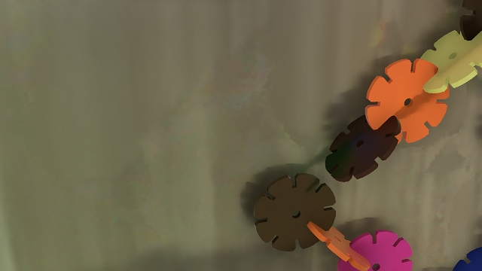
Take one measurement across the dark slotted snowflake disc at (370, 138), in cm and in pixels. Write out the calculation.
Real size ≈ 3.2 cm
Edges: (332, 176), (394, 115)
Apparent size = √((394 - 332)² + (176 - 115)²) = 87 px
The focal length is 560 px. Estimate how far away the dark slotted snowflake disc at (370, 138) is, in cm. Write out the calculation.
Distance = focal length × real size / apparent size = 560 × 3.2 / 87 = 20.6 cm
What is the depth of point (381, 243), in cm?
22.4
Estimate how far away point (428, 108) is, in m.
0.21
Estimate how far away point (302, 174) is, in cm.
20.7
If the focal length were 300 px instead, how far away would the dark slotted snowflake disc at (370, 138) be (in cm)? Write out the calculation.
Distance = focal length × real size / apparent size = 300 × 3.2 / 87 = 11.0 cm
